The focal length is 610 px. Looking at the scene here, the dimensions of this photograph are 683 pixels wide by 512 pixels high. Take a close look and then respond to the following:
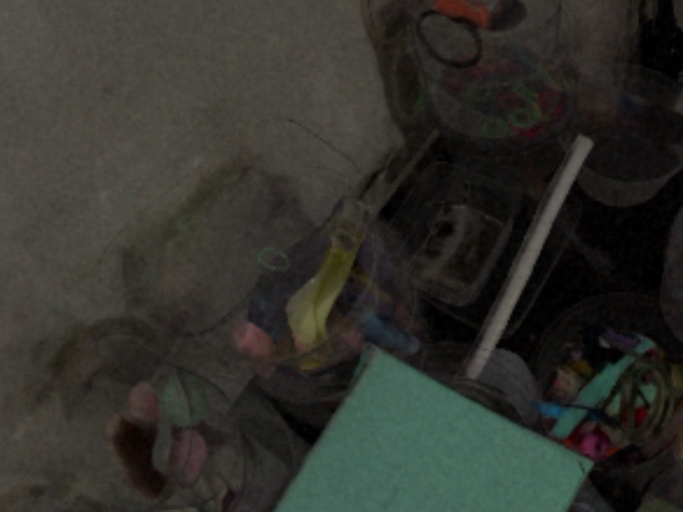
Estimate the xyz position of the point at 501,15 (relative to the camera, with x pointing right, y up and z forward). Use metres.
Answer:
(0.135, 0.207, 0.483)

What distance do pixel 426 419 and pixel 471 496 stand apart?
0.176 feet

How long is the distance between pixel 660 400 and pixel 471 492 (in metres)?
0.219

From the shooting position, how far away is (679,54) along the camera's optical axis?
1.043 m

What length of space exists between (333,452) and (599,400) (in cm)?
23.9

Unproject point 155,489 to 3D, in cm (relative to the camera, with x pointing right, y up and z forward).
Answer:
(-10.2, -12.6, 30.6)

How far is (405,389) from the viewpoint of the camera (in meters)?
0.360

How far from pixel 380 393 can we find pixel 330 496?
0.231ft

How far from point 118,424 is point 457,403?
191 mm

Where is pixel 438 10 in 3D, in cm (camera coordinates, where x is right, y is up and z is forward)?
(7.7, 20.3, 47.2)

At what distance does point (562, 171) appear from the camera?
49.8 cm

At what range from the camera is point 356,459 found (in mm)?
355

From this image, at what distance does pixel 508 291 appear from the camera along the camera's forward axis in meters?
0.480

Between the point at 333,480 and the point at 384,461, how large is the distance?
33 millimetres

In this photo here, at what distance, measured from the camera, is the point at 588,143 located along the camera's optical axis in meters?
0.498

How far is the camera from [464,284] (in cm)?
50.1

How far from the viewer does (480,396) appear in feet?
1.377

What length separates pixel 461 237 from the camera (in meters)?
0.510

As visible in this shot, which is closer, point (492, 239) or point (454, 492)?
point (454, 492)
